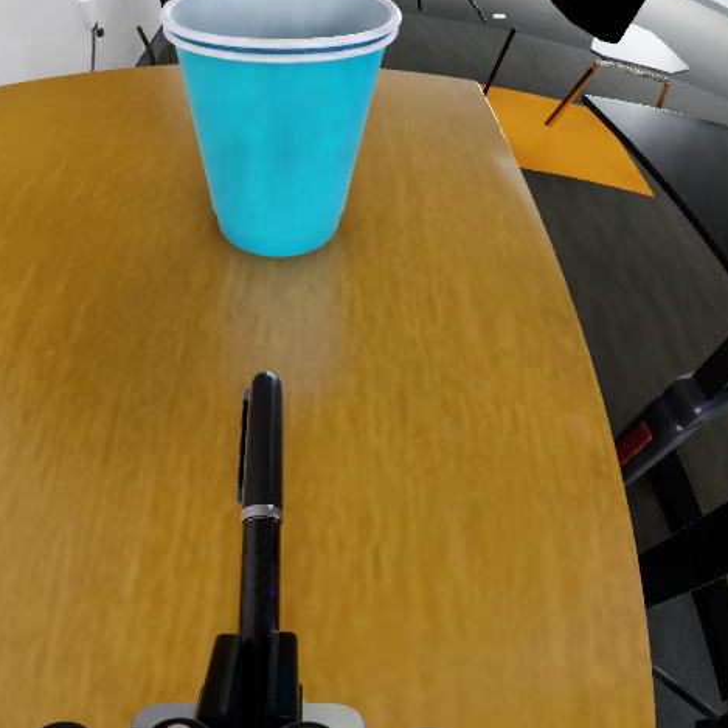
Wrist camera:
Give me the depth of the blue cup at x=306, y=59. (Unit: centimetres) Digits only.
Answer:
17.6
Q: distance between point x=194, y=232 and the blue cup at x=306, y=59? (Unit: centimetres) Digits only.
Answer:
13.2
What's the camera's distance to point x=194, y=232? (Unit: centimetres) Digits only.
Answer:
28.1
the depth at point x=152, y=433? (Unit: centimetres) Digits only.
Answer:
21.0
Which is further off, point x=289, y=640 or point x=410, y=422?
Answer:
point x=410, y=422
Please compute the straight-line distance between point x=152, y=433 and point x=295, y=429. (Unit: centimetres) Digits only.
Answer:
5.8
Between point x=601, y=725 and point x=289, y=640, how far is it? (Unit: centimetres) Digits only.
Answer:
14.0
